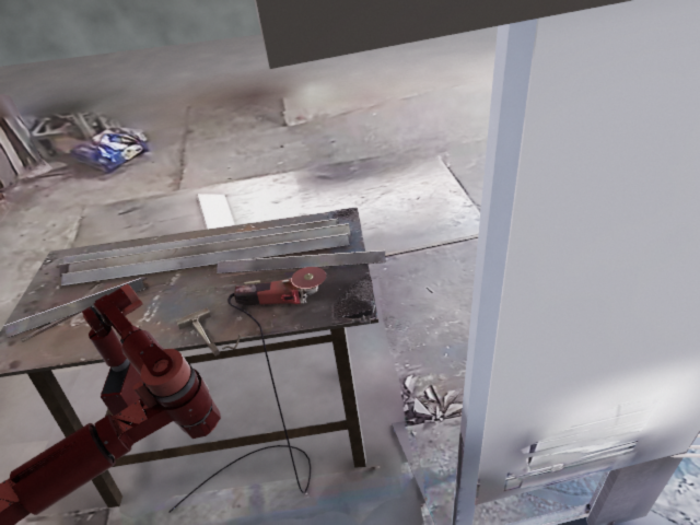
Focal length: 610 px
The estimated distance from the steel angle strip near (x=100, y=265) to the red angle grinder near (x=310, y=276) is eighty-one centimetres.
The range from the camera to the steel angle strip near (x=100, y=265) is two hundred fourteen centimetres.
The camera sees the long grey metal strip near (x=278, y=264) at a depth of two hundred three centimetres.
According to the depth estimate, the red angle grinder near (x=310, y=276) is one hundred eighty-four centimetres from the camera.
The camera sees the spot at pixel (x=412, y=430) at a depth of two hundred thirty-nine centimetres.
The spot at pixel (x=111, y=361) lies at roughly one hundred twenty-five centimetres from the camera.
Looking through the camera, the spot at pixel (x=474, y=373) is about one hundred twenty-five centimetres away.
